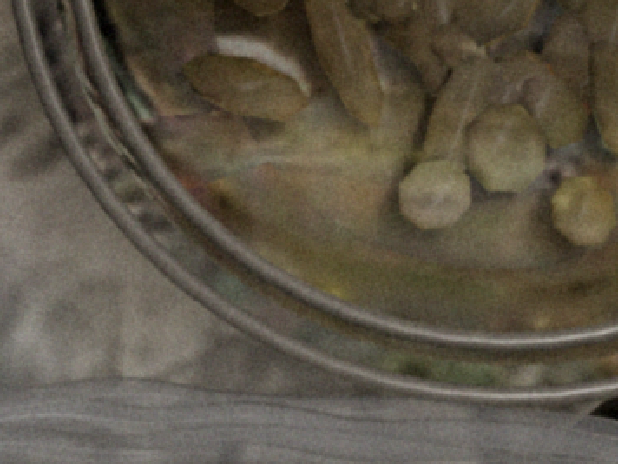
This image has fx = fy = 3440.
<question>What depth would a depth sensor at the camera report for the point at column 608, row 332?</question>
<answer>Around 27.0 in.</answer>
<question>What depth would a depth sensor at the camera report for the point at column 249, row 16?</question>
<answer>Around 29.8 in.</answer>
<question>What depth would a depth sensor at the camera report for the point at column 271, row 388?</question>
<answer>Around 29.1 in.</answer>
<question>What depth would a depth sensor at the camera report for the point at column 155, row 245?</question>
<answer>Around 27.0 in.</answer>
